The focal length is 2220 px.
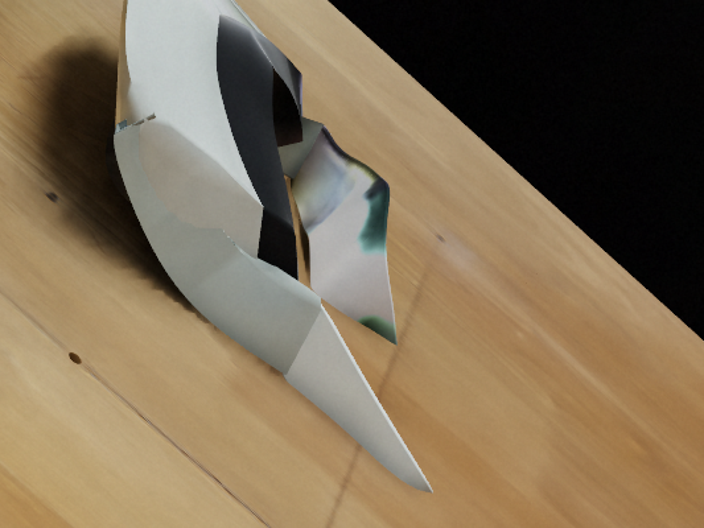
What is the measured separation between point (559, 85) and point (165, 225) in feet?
2.071

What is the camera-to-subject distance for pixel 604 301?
109.5 cm

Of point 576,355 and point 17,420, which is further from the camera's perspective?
point 576,355

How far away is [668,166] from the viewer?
1.386 metres

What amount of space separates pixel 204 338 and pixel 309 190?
0.149 metres

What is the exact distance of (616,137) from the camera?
1387mm

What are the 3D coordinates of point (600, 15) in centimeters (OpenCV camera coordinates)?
(15.1, -15.1, 134.9)

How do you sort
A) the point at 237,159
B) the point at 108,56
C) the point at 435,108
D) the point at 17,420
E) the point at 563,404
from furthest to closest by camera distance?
the point at 435,108 → the point at 563,404 → the point at 108,56 → the point at 237,159 → the point at 17,420

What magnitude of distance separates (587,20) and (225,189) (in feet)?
2.027

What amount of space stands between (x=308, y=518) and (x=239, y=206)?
0.114 m

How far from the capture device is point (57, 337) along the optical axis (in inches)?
28.41

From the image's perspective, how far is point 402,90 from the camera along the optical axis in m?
1.113

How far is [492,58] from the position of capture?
4.505ft

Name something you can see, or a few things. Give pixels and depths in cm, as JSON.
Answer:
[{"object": "white vr headset", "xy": [175, 131], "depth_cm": 76.0}]

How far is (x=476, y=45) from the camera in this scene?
4.509 ft

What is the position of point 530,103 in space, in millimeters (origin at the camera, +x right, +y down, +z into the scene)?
(111, -100, 1377)

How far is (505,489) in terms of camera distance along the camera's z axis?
869 millimetres

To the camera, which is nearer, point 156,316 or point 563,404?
point 156,316
